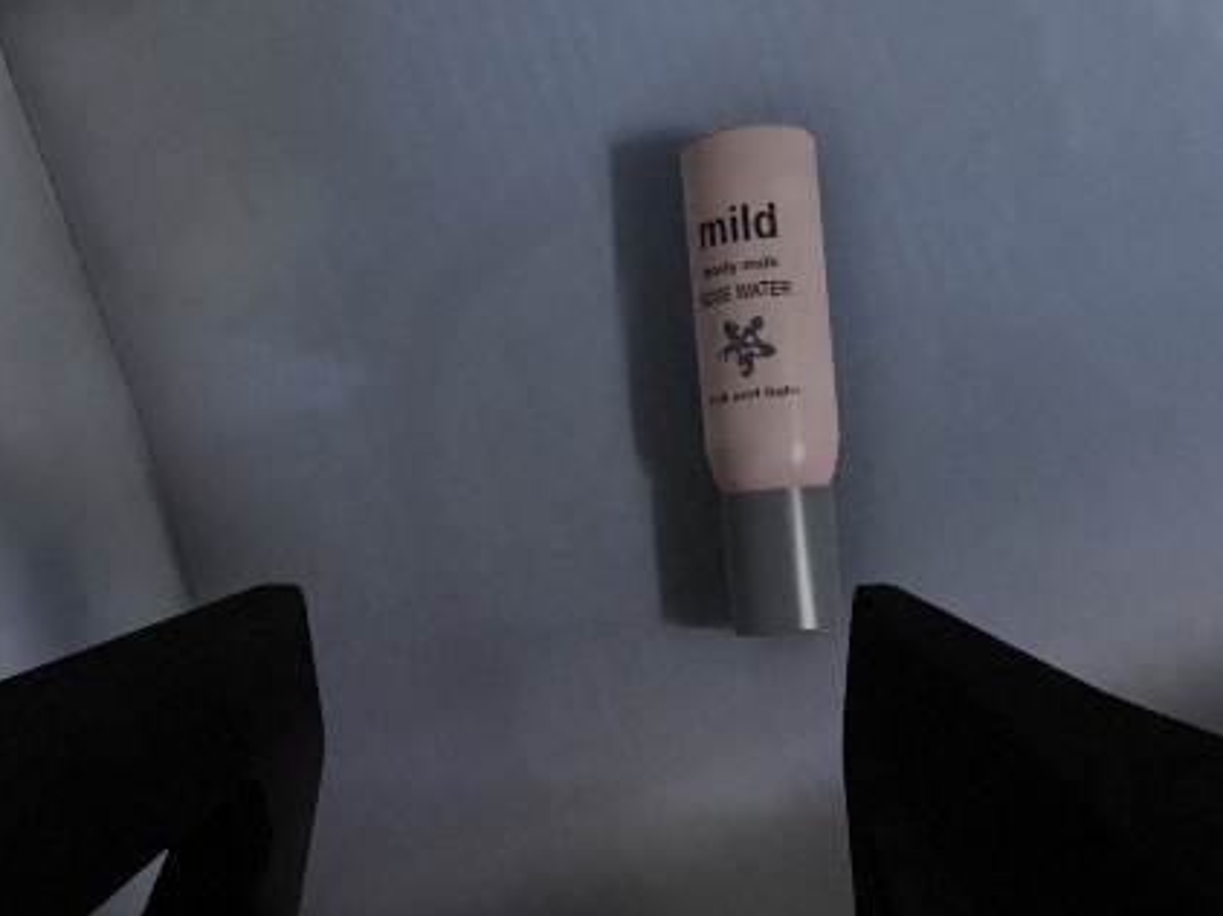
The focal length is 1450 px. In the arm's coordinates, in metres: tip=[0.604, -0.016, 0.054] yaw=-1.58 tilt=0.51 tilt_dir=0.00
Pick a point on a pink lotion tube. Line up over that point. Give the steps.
Pink lotion tube: at (775, 259)
Spot straight below the gripper: (632, 605)
Gap right in the picture ≈ 0.021 m
Gap up in the picture ≈ 0.049 m
Picture right, in the arm's axes = (cos(yaw), sin(yaw)) = (cos(-1.58), sin(-1.58)) = (-0.009, -1.000)
Picture up, in the arm's axes = (-sin(yaw), cos(yaw)) = (1.000, -0.009)
Move = gap right × picture right + gap up × picture up = 0.021 × (-0.009, -1.000) + 0.049 × (1.000, -0.009) = (0.049, -0.021) m
Goal = tip + move = (0.604, -0.016) + (0.049, -0.021) = (0.653, -0.037) m
Distance to move = √(0.049² + (-0.021)²) = 0.053 m
Lined up already (within 0.02 m)? 0.053 ≥ 0.02, so no
